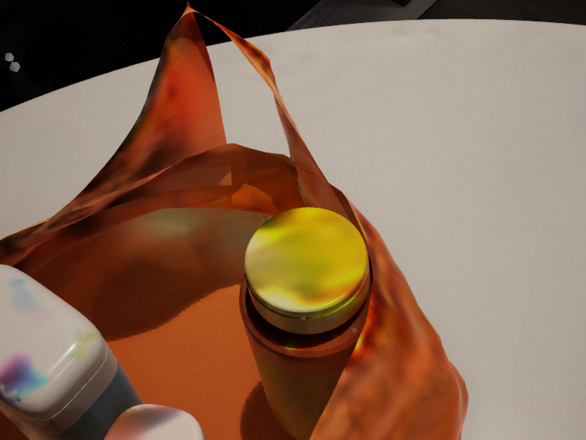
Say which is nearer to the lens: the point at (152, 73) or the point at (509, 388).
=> The point at (509, 388)
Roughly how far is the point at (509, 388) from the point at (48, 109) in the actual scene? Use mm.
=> 281 mm
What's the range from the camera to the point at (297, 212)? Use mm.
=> 278 mm
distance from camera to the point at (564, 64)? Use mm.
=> 447 mm
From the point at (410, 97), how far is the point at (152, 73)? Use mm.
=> 143 mm
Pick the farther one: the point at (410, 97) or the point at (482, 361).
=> The point at (410, 97)
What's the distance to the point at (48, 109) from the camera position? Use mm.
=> 467 mm
